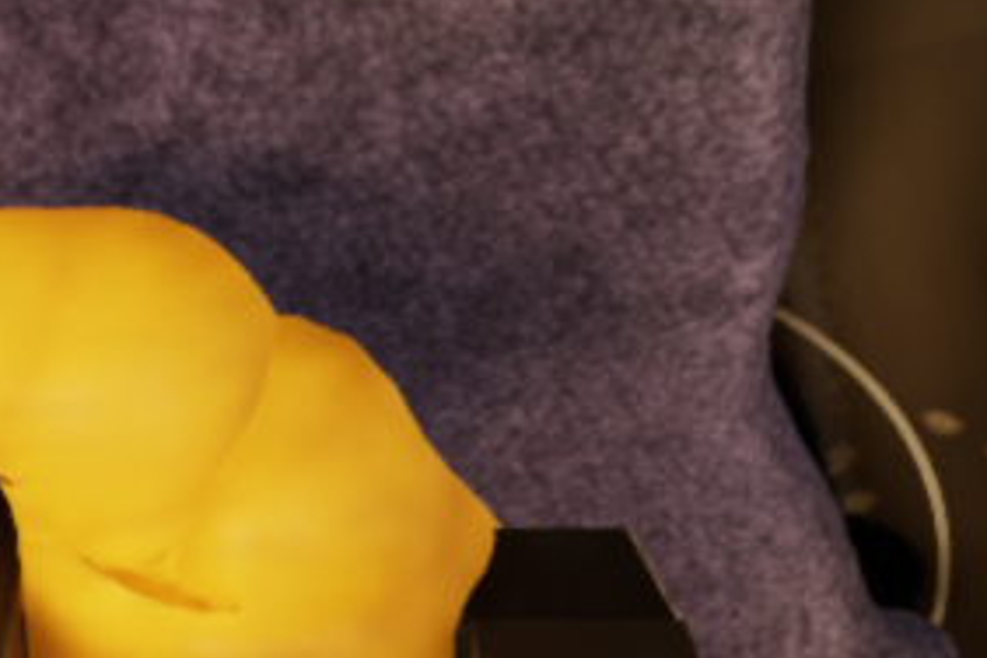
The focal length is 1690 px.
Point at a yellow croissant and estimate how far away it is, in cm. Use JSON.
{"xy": [253, 558], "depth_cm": 9.9}
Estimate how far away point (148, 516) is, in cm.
10.0
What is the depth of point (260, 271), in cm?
12.9
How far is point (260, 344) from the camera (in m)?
0.104
